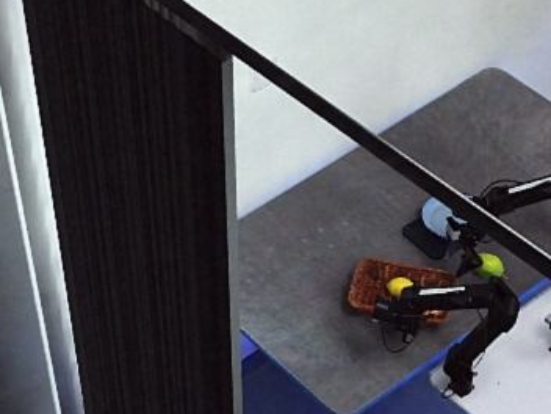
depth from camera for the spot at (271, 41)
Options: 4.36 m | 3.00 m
4.36 m
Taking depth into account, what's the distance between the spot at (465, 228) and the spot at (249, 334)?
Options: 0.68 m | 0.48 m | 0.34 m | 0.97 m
0.68 m
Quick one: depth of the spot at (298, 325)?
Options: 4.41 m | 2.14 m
4.41 m
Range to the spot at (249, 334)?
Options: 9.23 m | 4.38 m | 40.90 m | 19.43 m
4.38 m
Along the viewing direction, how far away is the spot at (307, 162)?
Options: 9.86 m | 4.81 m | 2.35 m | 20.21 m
4.81 m
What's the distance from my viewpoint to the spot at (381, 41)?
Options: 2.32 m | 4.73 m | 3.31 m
4.73 m
